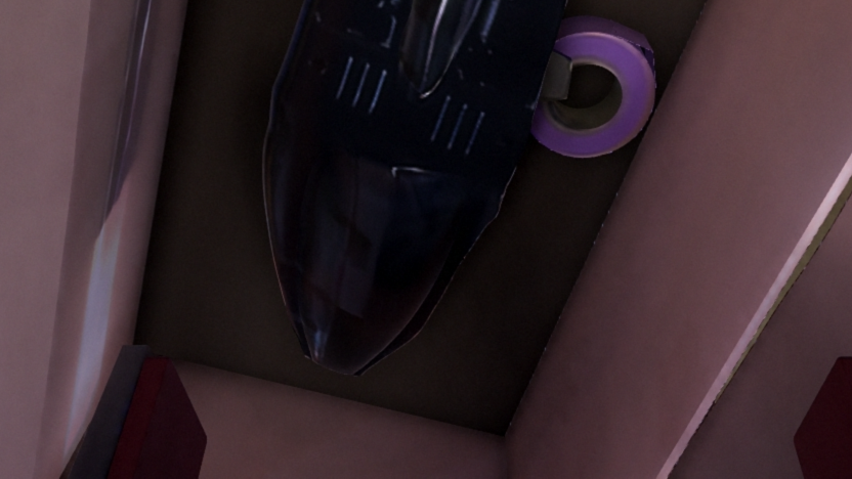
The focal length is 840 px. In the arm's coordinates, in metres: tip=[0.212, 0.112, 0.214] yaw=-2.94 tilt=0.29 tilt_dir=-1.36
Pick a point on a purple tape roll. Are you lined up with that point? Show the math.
Purple tape roll: at (638, 73)
Spot straight below the gripper: (486, 53)
Offset right in the image ≈ 0.049 m
Offset up in the image ≈ -0.012 m
Image right, in the arm's axes = (cos(yaw), sin(yaw)) = (cos(-2.94), sin(-2.94)) = (-0.980, -0.200)
Image up, in the arm's axes = (-sin(yaw), cos(yaw)) = (0.200, -0.980)
Move = offset right × image right + offset up × image up = 0.049 × (-0.980, -0.200) + (-0.012) × (0.200, -0.980) = (-0.050, 0.002) m
Goal = tip + move = (0.212, 0.112) + (-0.050, 0.002) = (0.162, 0.114) m
Distance to move = √((-0.050)² + 0.002²) = 0.050 m
Lined up (within 0.02 m)? 0.050 ≥ 0.02, so no
